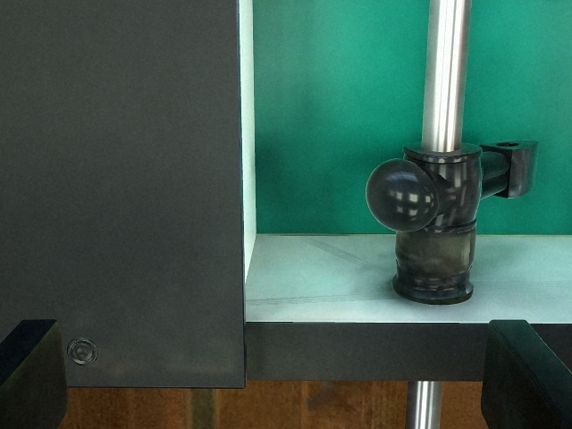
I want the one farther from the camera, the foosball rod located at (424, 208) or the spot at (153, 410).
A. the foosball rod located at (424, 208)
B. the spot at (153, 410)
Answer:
B.
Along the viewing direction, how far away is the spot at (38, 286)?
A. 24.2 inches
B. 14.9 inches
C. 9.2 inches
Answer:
C.
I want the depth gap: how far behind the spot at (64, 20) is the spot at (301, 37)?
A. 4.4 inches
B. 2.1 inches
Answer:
A.
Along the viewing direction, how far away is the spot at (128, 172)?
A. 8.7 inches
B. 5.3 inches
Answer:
A.
